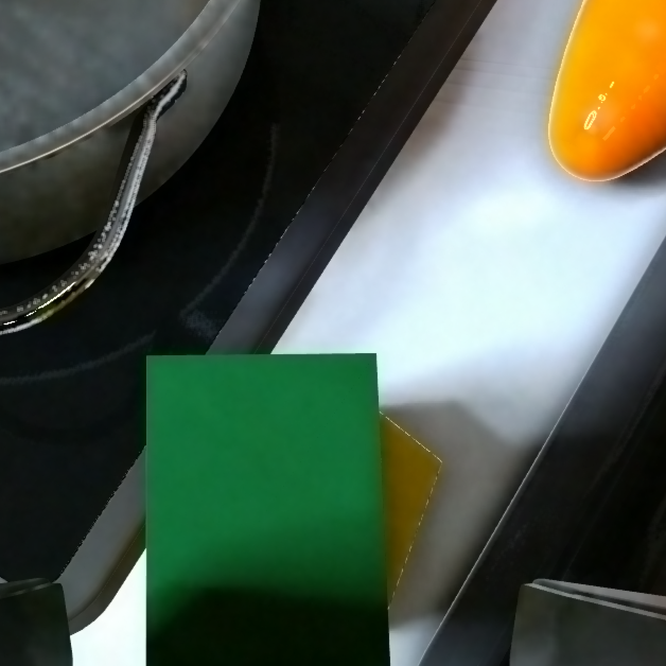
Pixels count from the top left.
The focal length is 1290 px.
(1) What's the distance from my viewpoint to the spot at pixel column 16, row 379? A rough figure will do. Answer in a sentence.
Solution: It's 22 cm away.
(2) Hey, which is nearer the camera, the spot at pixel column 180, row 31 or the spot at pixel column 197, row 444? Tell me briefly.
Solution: Looks like the spot at pixel column 197, row 444.
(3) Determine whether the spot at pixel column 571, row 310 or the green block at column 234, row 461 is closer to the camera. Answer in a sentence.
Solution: Pretty sure it's the green block at column 234, row 461.
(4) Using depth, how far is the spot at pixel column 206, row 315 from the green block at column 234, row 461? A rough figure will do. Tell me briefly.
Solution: Looks like 9 cm.
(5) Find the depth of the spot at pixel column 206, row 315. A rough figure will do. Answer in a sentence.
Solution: The depth is 23 cm.
